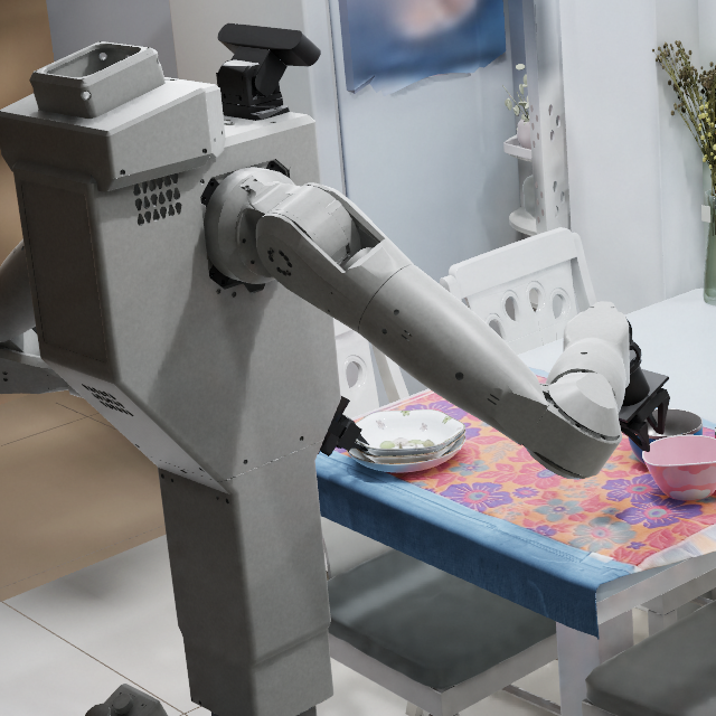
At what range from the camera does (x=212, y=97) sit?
2.534m

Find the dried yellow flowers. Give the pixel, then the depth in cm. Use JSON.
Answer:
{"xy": [710, 153], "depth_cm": 382.5}

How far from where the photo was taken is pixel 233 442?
106.28 inches

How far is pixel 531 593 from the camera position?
2.916m

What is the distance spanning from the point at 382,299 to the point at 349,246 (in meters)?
0.108

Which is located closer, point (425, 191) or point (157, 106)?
point (157, 106)

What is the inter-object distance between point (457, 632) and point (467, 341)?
1.052 m

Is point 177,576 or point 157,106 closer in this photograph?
point 157,106

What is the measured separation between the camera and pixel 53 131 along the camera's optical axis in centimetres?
250.1

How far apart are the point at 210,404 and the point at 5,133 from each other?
0.455 metres

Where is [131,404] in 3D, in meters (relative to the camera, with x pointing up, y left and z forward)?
(-0.062, 0.301, 2.594)

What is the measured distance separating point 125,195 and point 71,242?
102 millimetres

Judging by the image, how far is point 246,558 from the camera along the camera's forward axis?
2.759m

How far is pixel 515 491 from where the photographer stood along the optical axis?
3.139m

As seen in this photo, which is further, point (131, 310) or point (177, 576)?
point (177, 576)

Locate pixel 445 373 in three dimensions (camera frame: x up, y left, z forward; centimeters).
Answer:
(-1.9, -10.9, 242.8)

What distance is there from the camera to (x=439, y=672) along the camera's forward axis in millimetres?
3257

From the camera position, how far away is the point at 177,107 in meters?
2.470
